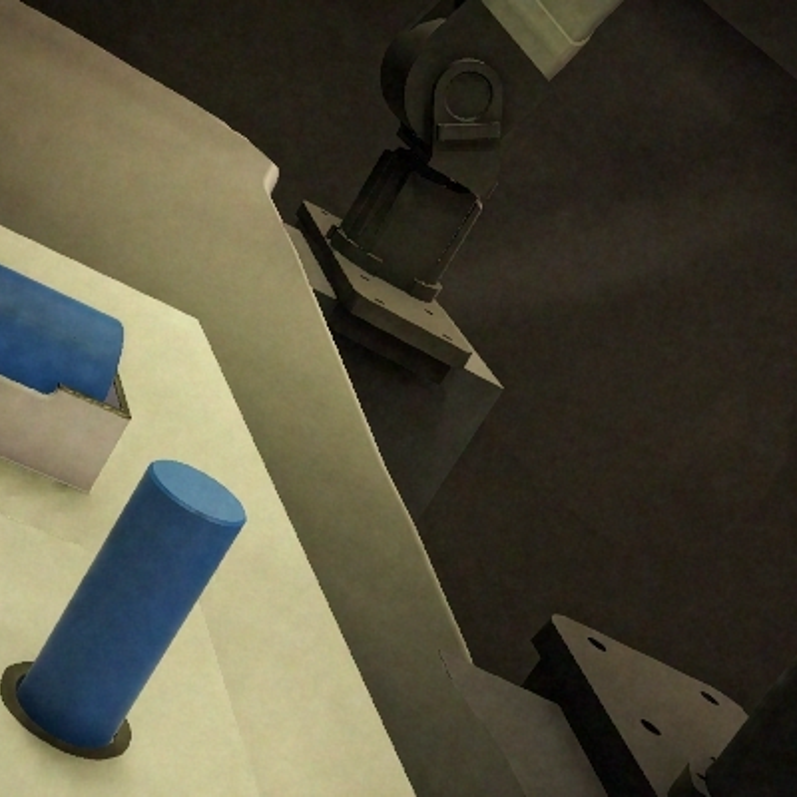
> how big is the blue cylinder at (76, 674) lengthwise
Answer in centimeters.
4.4 cm
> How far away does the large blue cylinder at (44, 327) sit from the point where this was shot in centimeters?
30.1 cm
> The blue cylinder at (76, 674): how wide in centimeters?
1.6 cm
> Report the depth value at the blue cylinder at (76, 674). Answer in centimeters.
20.2 cm
